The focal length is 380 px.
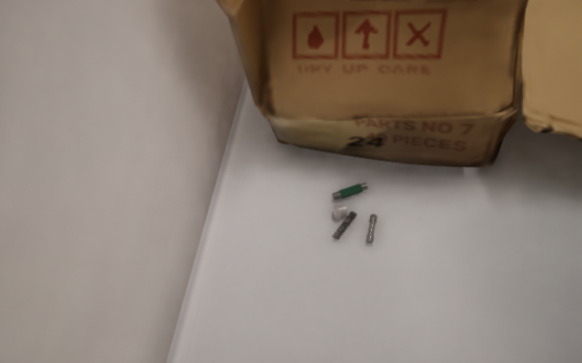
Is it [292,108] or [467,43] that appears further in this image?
[292,108]

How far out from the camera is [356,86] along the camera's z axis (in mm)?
224

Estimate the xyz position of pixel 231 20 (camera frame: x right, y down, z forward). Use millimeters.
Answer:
(-30, -82, 193)

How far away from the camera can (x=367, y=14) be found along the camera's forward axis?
21.2cm

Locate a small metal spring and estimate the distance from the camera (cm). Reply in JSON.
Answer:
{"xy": [347, 222], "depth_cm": 24.4}

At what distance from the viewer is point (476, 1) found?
0.632ft

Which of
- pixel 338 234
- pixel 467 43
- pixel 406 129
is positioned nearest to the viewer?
pixel 467 43

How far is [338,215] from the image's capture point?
24.6 cm

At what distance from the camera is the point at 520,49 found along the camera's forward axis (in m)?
0.237

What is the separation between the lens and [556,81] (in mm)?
226

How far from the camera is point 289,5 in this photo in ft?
0.740

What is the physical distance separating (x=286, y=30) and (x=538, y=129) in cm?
15.3

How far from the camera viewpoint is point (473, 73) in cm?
20.5

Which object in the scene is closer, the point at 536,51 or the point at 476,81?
the point at 476,81

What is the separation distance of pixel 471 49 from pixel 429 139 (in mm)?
54

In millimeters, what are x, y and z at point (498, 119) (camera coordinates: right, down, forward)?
(116, -35, 211)

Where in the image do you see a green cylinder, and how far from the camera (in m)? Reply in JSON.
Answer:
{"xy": [342, 195], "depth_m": 0.256}

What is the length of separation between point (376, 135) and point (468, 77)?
60 millimetres

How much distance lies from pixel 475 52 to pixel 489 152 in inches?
2.66
